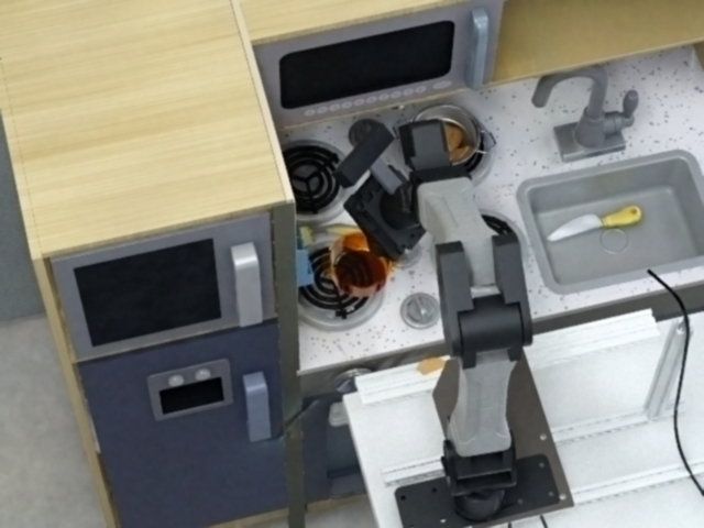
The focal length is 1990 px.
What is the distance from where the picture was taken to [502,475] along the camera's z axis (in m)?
2.42

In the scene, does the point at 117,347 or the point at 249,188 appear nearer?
the point at 249,188

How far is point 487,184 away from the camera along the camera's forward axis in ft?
9.11

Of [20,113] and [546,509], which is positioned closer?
[20,113]

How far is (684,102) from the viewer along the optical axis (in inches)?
111.84

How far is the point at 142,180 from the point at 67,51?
200 millimetres

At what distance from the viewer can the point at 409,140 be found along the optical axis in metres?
2.44

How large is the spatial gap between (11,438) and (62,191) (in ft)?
3.57

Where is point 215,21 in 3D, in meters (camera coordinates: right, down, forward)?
(-0.162, -0.287, 2.355)

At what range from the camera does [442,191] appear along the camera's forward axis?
2.31 m

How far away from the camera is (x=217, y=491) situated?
9.634ft

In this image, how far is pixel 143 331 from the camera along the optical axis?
2425 millimetres

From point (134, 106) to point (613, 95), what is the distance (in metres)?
0.83

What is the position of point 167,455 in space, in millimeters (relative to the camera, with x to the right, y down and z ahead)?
(-257, 268, 2776)

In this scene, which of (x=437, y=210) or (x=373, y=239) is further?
(x=373, y=239)

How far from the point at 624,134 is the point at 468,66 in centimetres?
40.5

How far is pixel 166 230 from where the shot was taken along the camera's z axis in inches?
87.95
